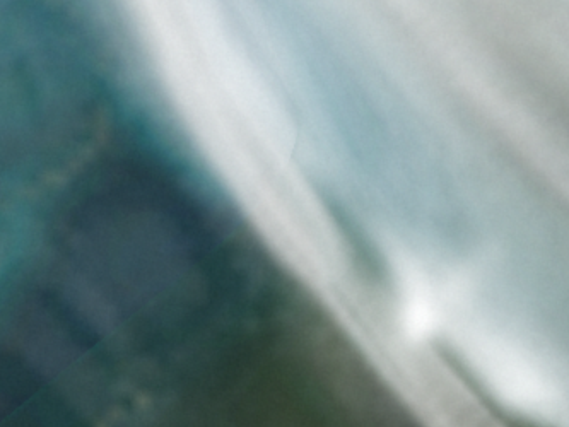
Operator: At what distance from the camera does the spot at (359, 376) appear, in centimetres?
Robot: 10.8 cm.
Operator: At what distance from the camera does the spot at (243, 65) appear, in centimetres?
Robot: 9.9 cm.
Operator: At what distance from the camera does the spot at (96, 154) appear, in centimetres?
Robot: 10.4 cm.
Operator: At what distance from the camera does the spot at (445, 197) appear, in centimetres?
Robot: 6.5 cm.
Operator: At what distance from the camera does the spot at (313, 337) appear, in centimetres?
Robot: 10.9 cm.
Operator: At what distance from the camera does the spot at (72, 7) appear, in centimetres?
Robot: 9.9 cm.
